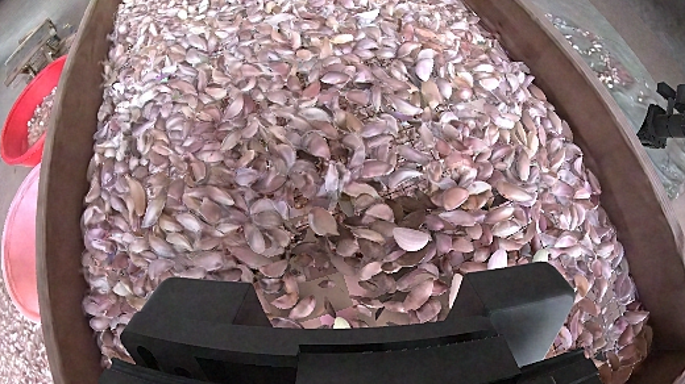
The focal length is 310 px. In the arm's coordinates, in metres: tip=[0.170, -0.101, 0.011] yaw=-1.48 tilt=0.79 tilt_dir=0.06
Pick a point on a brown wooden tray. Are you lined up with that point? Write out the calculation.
Brown wooden tray: pixel (636, 212)
Going straight down, the gripper lands at: (354, 324)
Error right in the picture ≈ 0.247 m
Error up in the picture ≈ 0.050 m
Picture right, in the arm's axes = (cos(yaw), sin(yaw)) = (cos(-1.48), sin(-1.48)) = (0.091, -0.996)
Picture up, in the arm's axes = (-sin(yaw), cos(yaw)) = (0.996, 0.091)
Move = error right × picture right + error up × picture up = 0.247 × (0.091, -0.996) + 0.050 × (0.996, 0.091) = (0.072, -0.241) m
Goal = tip + move = (0.170, -0.101) + (0.072, -0.241) = (0.242, -0.342) m
Length of the move = √(0.072² + (-0.241)²) = 0.252 m
Lined up (within 0.02 m)? 0.252 ≥ 0.02, so no
